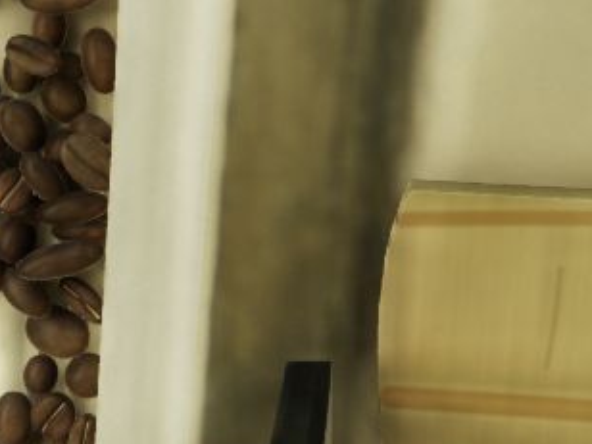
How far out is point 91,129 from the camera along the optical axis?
7.01 inches

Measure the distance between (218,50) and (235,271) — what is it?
1.30 inches

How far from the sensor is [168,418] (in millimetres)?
145

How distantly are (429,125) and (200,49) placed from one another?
47mm

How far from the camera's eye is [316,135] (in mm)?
159

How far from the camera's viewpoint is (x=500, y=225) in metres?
0.155

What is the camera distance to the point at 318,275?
171mm

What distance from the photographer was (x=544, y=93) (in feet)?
0.517

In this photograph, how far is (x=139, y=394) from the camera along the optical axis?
145mm

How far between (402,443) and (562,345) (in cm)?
3.2

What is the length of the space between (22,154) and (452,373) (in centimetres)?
8.9

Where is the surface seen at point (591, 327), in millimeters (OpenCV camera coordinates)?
(48, 17, 158)

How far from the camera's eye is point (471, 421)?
0.540 ft

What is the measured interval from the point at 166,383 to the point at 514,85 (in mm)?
73

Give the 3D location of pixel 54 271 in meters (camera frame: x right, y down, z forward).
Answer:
(-0.044, 0.009, 0.182)

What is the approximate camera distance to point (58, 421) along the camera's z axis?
0.193 metres

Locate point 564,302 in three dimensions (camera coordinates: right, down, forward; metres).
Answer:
(0.044, 0.013, 0.157)

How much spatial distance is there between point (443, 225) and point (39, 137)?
7.5 centimetres
